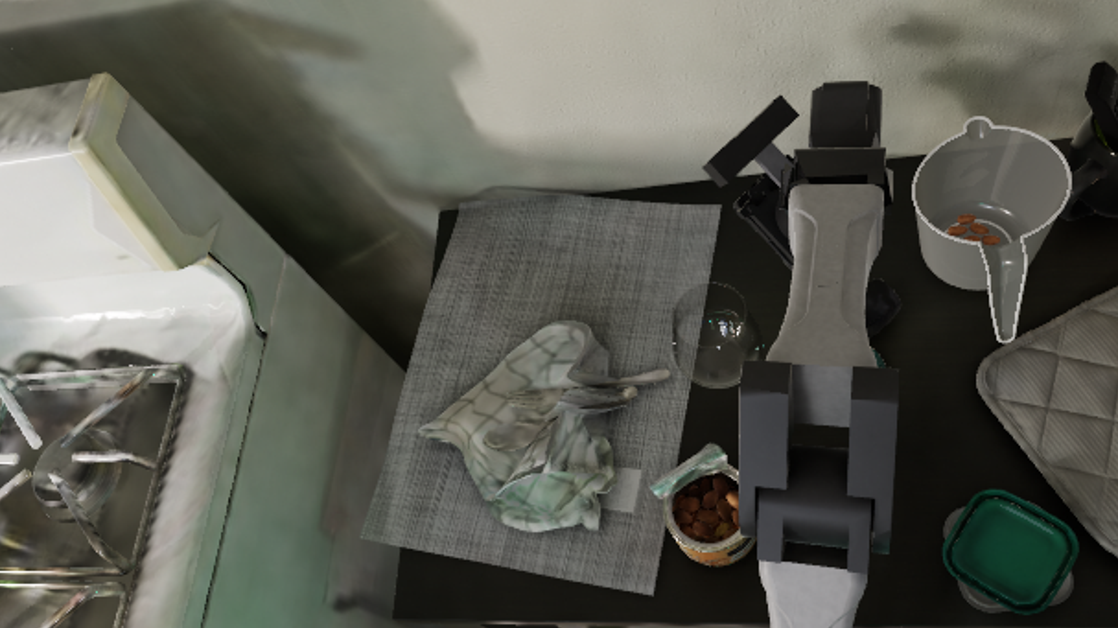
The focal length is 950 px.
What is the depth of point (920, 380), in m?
0.937
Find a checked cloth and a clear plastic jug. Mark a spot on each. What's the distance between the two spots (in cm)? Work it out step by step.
Checked cloth: pixel (531, 494), depth ≈ 99.3 cm
Clear plastic jug: pixel (1023, 197), depth ≈ 95.2 cm
Offset across the image ≈ 57.8 cm
Depth offset = 99.3 - 95.2 = 4.1 cm
Straight-line distance = √(offset across the image² + depth offset²) = √(57.8² + 4.1²) = 57.9 cm
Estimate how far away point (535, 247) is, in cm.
113.7
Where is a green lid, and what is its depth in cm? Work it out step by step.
Location: (1036, 547)
Edge pixels: (984, 596), (1035, 506)
Apparent span = √((1035 - 984)² + (596 - 506)²) = 103 px
True span ≈ 9.1 cm
Distance from the camera = focal length · true span / apparent span = 950 · 9.1 / 103 = 83.9 cm
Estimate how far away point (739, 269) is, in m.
1.048
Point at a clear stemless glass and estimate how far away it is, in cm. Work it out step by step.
Location: (715, 358)
Edge pixels: (718, 281), (718, 388)
Apparent span = 388 - 281 = 107 px
True span ≈ 10.7 cm
Distance from the camera = focal length · true span / apparent span = 950 · 10.7 / 107 = 95.0 cm
